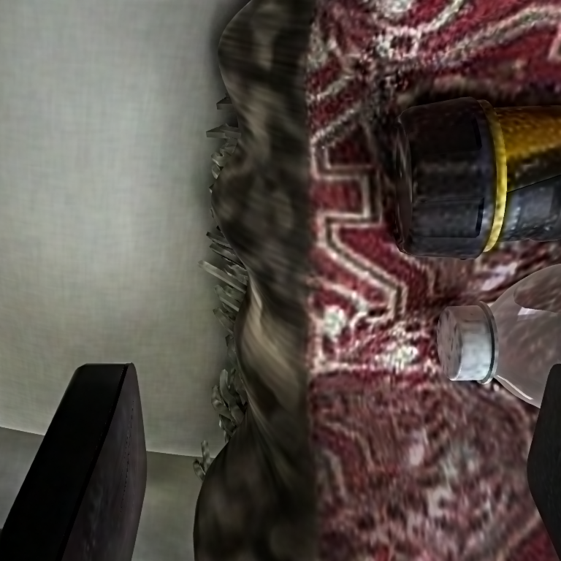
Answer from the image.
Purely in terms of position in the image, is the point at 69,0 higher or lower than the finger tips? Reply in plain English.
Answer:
In the image, the point at 69,0 appears higher than the finger tips.
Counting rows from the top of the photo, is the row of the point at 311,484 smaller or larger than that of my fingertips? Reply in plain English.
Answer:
The row number is larger for the point at 311,484.
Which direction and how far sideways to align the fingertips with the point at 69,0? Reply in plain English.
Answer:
The lateral offset of the point at 69,0 from the gripper fingertips is 91mm left.
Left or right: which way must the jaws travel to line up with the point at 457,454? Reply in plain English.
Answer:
Relative to the gripper, the point at 457,454 is on the right.
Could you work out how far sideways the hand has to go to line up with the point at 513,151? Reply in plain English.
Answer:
To be in line with the point at 513,151, the fingertips should slide 69mm right.
